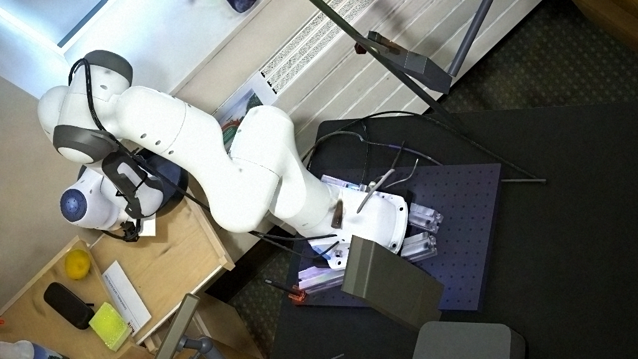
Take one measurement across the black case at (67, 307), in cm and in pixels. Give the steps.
Real span ≈ 5.9 cm
Edges: (62, 316), (75, 295)
Apparent span = √((75 - 62)² + (316 - 295)²) = 25 px
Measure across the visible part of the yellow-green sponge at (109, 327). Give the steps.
Real span ≈ 7.1 cm
Edges: (99, 336), (121, 317)
Apparent span = √((121 - 99)² + (336 - 317)²) = 29 px
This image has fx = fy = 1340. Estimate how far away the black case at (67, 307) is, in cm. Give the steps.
Distance = focal length × real span / apparent span = 1340 × 5.9 / 25 = 316.2 cm
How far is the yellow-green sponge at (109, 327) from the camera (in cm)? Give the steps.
Distance = focal length × real span / apparent span = 1340 × 7.1 / 29 = 328.1 cm
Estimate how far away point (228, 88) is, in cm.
346.4
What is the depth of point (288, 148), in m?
2.579
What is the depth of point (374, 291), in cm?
255.4
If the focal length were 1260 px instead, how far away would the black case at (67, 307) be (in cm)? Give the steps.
Distance = focal length × real span / apparent span = 1260 × 5.9 / 25 = 297.4 cm
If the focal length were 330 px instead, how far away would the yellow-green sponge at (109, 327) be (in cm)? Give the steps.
Distance = focal length × real span / apparent span = 330 × 7.1 / 29 = 80.8 cm
